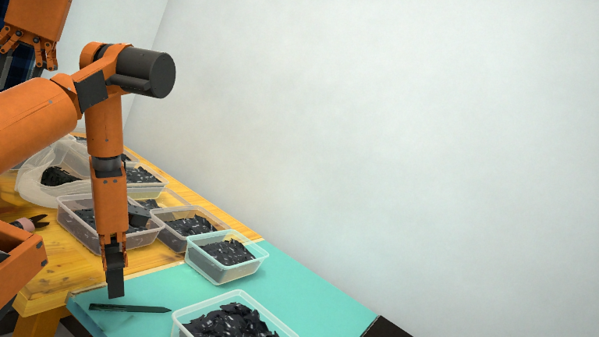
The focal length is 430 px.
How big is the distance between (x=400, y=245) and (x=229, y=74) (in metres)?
0.68

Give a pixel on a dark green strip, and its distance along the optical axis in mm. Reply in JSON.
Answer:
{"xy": [141, 308], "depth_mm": 682}

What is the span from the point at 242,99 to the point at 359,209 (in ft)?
1.51

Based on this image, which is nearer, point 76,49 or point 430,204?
point 430,204

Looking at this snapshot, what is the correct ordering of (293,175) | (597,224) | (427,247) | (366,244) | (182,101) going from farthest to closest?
1. (182,101)
2. (293,175)
3. (366,244)
4. (427,247)
5. (597,224)

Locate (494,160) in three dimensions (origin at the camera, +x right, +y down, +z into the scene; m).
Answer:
(0.429, -0.018, 0.939)

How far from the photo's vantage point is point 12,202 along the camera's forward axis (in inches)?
31.85

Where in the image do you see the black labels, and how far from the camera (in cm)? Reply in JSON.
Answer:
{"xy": [223, 325], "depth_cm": 69.1}

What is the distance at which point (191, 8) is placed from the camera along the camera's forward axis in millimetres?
1303

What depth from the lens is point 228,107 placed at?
124.7 centimetres

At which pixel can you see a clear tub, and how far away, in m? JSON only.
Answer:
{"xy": [72, 226], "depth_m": 0.782}

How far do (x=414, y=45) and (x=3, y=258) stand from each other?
3.103 feet

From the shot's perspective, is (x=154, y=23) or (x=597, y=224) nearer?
(x=597, y=224)

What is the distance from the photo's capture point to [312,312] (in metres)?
0.90

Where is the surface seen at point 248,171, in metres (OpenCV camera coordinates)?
(-0.146, 0.008, 1.218)

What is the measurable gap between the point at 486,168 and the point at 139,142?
1050 mm

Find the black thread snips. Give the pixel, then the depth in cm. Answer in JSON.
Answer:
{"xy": [30, 224], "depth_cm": 73.6}

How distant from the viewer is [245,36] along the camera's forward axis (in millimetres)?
1219

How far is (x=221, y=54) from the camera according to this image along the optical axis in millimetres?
1256

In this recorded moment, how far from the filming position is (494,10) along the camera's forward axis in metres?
0.94

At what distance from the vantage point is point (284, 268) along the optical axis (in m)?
1.04
